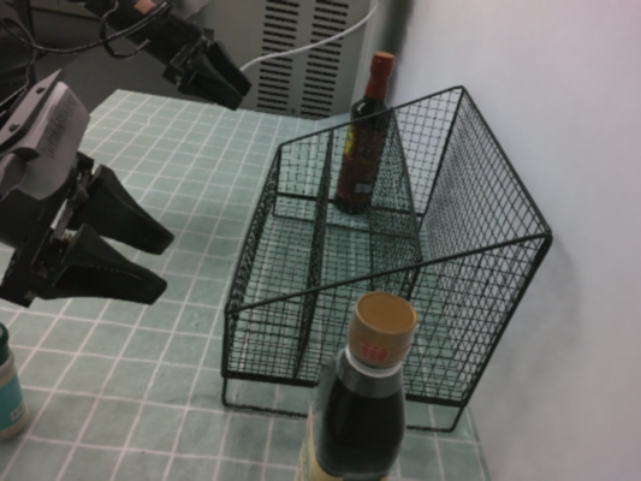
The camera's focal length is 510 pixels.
From the viewpoint of this photo, the black wire rack seen at 227,334 is 43.5 cm away.
In this image, the depth of the point at 597,3 is roughly 39.2 cm.
The distance separating the black wire rack seen at 227,334 and the dark vinegar bottle seen at 351,421 is roughly 19.5 cm.
The Euclidean distance from the point at 325,469 to the point at 368,42 measures 188.7 cm.
